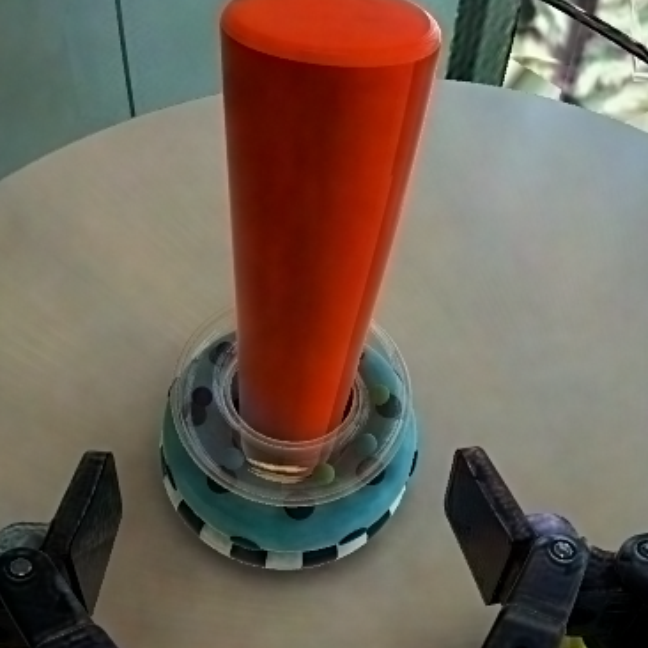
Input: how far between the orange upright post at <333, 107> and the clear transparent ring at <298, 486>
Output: About 0.114 m, straight-line.
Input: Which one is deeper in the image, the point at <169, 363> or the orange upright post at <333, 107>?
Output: That would be the point at <169, 363>.
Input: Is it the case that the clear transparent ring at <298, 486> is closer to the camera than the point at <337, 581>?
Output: Yes.
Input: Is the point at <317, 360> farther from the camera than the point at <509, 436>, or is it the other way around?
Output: The point at <509, 436> is more distant.
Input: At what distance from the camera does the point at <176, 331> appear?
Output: Looks like 0.271 m.
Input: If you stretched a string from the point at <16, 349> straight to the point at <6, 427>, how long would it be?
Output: Roughly 0.047 m in a straight line.
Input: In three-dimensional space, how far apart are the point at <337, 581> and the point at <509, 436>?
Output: approx 0.108 m
